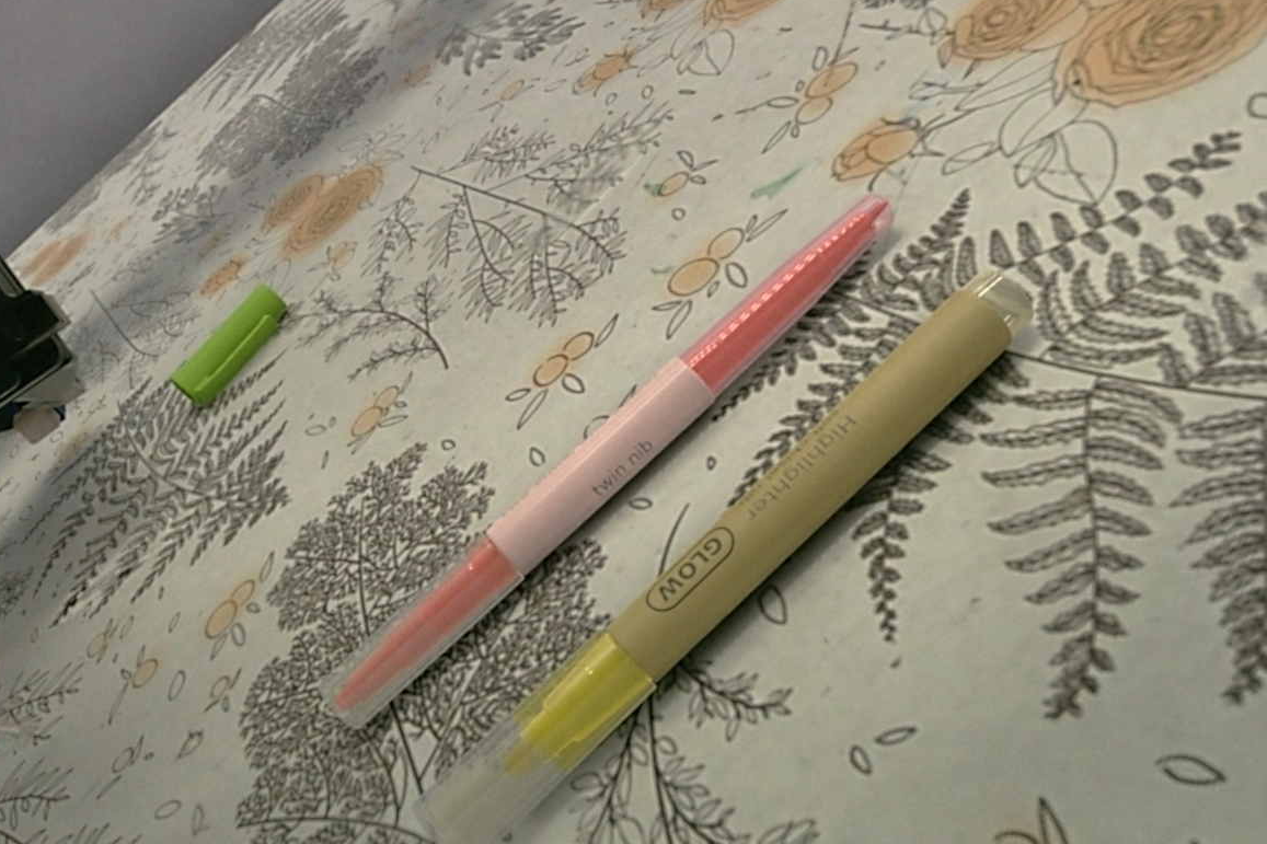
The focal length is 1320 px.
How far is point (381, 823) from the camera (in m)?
0.22
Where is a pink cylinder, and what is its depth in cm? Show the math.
Pixel: (440, 613)
Endpoints: (332, 711), (502, 556)
Apparent size = sqrt((502 - 332)**2 + (711 - 556)**2) = 230 px
Physical size ~ 4.1 cm
Distance = focal length * physical size / apparent size = 1320 * 4.1 / 230 = 23.5 cm
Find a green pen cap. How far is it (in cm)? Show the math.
Pixel: (221, 356)
Endpoints: (185, 396), (279, 296)
Apparent size = sqrt((279 - 185)**2 + (396 - 296)**2) = 137 px
Physical size ~ 4.3 cm
Distance = focal length * physical size / apparent size = 1320 * 4.3 / 137 = 41.4 cm
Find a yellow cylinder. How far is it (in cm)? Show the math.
Pixel: (551, 724)
Endpoints: (434, 842), (629, 659)
Apparent size = sqrt((629 - 434)**2 + (842 - 659)**2) = 267 px
Physical size ~ 3.9 cm
Distance = focal length * physical size / apparent size = 1320 * 3.9 / 267 = 19.3 cm
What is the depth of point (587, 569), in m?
0.23
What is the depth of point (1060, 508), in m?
0.18
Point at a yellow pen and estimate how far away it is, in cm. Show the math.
Pixel: (784, 507)
Endpoints: (627, 657), (1017, 285)
Apparent size = sqrt((1017 - 627)**2 + (657 - 285)**2) = 539 px
Physical size ~ 8.1 cm
Distance = focal length * physical size / apparent size = 1320 * 8.1 / 539 = 19.8 cm
